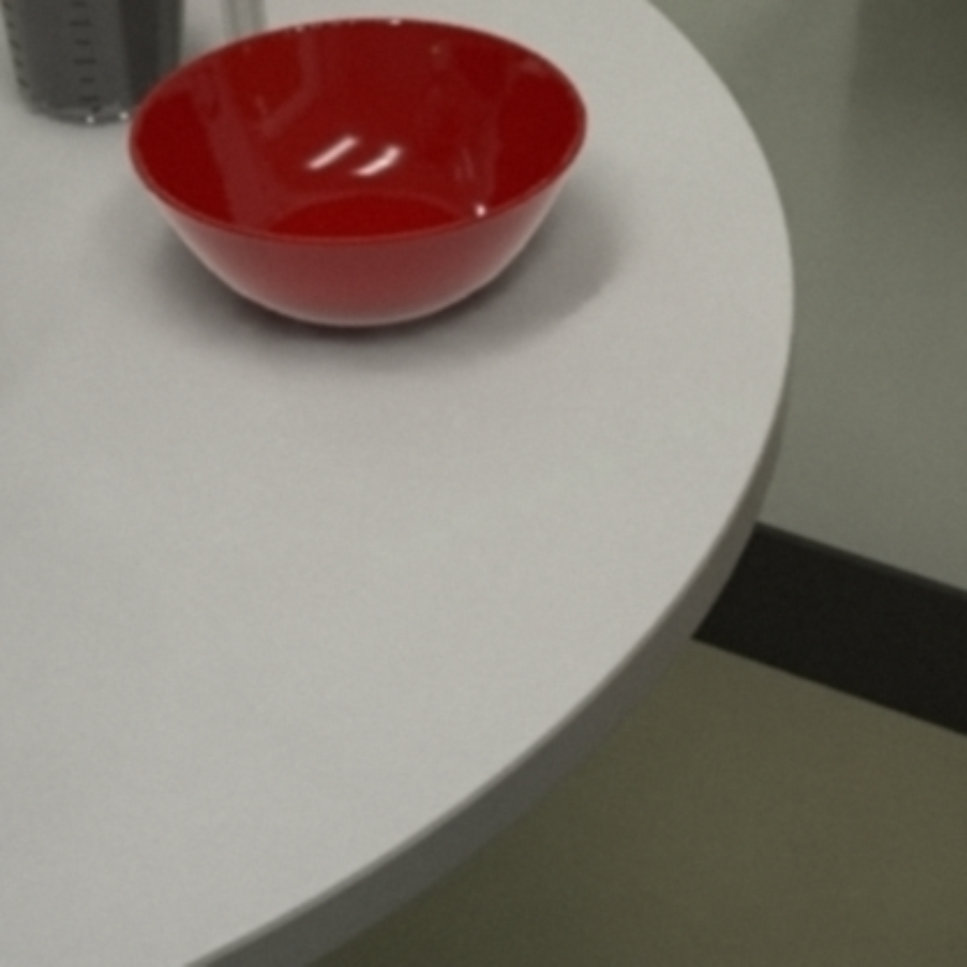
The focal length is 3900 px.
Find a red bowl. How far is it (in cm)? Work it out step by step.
Location: (467, 155)
Opposite edges: (136, 171), (570, 171)
Span in pixels = 570 - 136 = 434 px
True span ≈ 15.2 cm
Depth = focal length * true span / span in pixels = 3900 * 15.2 / 434 = 136.6 cm
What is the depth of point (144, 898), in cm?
110.3
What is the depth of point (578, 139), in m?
1.346
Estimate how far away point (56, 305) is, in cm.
138.1
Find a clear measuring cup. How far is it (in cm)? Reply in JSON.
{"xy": [105, 12], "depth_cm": 146.2}
